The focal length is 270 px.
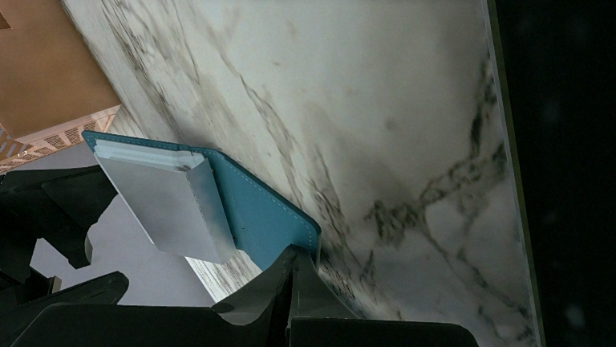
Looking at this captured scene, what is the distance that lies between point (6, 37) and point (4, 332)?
0.806ft

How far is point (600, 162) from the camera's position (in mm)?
43

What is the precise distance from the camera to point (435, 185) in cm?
6.9

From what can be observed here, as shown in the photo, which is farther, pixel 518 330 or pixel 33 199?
pixel 33 199

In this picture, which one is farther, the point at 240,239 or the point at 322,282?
the point at 240,239

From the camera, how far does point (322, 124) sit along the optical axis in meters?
0.087

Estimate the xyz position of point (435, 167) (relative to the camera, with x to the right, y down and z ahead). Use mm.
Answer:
(31, -1, 66)

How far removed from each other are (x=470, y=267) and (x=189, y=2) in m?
0.130

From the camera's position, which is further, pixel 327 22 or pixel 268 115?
pixel 268 115

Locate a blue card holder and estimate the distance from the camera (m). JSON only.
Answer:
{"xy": [200, 205], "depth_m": 0.167}

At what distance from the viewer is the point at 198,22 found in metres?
0.107

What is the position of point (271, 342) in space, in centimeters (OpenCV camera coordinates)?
(-1.0, 4.5, 7.2)

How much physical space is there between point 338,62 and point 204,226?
14.9cm

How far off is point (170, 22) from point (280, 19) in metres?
0.075

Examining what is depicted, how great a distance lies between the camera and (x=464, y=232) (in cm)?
7.0

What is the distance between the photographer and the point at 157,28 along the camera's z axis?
13.5 cm

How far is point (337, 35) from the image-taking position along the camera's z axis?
67mm

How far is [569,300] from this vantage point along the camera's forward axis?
2.39 inches
